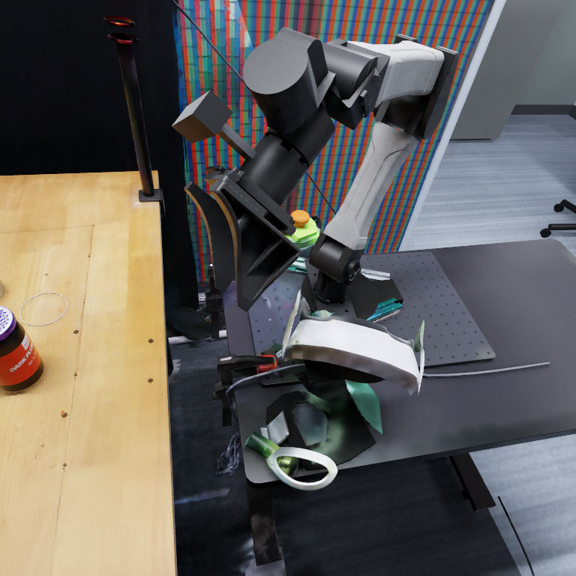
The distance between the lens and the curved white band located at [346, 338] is 0.52 metres.
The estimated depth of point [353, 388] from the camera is 0.69 metres.
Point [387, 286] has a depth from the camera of 0.86 metres.
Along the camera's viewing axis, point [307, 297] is 0.81 metres out.
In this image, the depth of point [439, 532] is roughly 1.36 metres.
